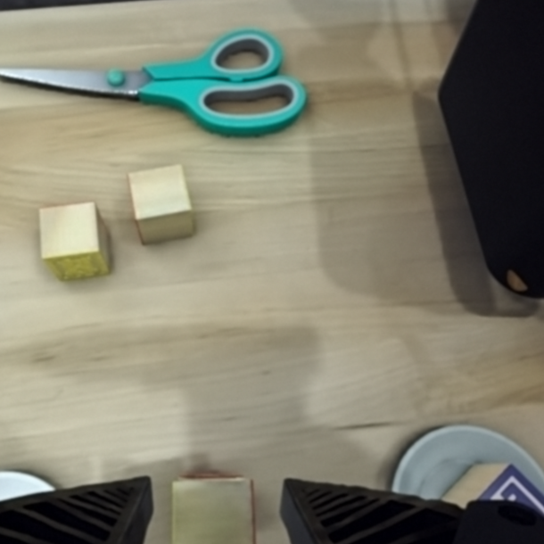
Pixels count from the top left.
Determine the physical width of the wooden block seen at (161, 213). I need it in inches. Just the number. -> 1.2
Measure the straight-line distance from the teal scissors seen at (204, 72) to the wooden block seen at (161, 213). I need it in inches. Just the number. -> 4.7
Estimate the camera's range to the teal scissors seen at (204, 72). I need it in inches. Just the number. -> 11.1
